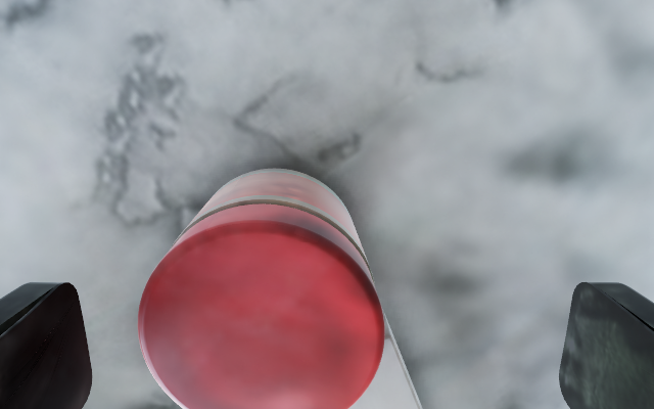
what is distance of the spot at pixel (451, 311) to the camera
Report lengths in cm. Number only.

13

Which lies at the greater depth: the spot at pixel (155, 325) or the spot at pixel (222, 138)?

spot at pixel (222, 138)

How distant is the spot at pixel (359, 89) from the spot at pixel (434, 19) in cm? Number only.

3

